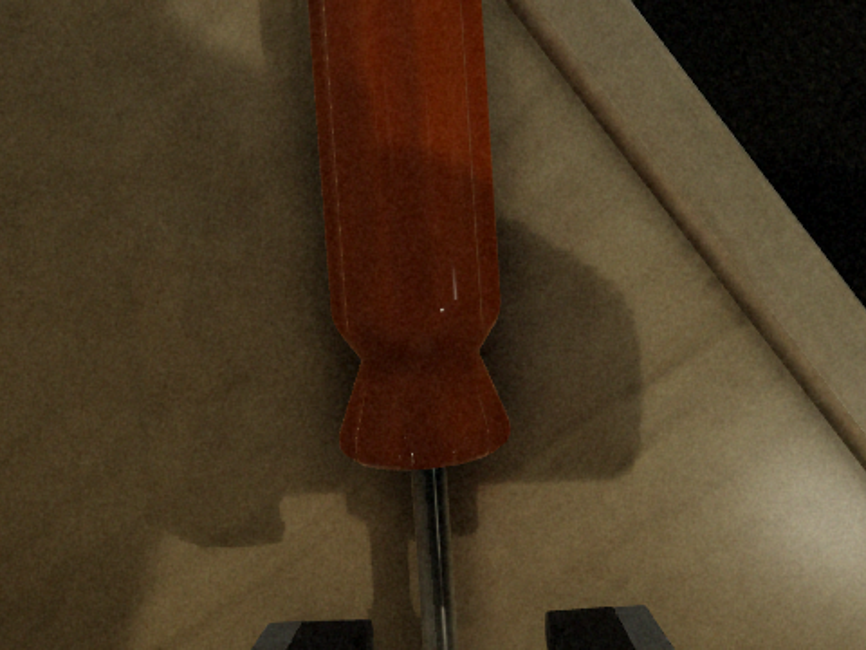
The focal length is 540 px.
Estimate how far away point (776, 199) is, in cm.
11.1
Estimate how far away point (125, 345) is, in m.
0.11
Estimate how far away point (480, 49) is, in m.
0.09
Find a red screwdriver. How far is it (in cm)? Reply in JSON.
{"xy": [405, 318], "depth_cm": 8.4}
